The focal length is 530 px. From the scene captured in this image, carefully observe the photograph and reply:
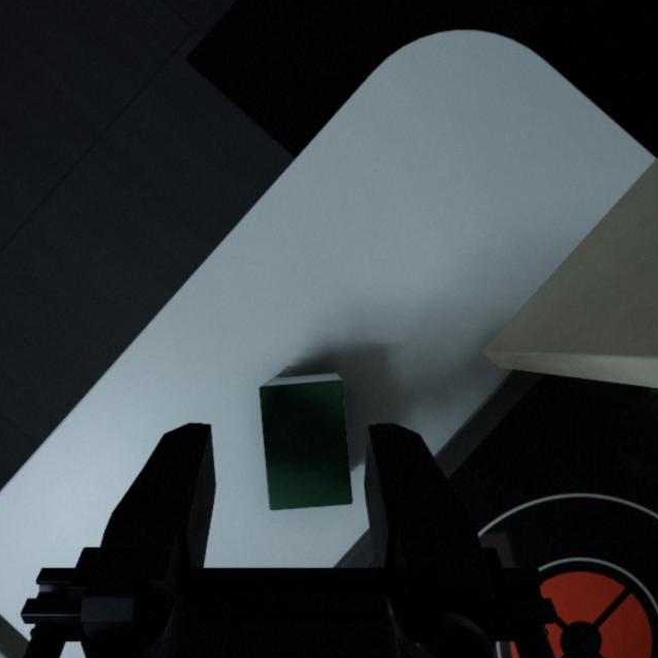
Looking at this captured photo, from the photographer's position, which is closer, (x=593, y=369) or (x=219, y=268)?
(x=593, y=369)

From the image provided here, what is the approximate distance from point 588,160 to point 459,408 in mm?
103

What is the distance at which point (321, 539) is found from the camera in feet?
0.64

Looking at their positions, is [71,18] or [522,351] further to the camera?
[71,18]

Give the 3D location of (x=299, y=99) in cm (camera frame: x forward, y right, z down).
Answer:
(75.4, -4.3, -32.3)

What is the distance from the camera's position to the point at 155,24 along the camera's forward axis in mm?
759

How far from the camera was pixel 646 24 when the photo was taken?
76.7cm

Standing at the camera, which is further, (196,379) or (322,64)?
(322,64)

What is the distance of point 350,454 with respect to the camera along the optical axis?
196 mm

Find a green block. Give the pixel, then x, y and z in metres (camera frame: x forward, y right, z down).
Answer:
(297,458), at (0.158, -0.010, 0.040)

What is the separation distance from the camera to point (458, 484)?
19.2cm

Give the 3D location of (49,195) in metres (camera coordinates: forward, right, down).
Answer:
(0.749, -0.404, -0.193)

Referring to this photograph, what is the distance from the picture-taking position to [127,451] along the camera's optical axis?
7.66 inches

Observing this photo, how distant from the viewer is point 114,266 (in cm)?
74.8

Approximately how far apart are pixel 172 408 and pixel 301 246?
78mm

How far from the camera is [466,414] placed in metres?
0.20

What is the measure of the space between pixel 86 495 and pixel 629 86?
863 mm

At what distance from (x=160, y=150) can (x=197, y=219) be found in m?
0.11
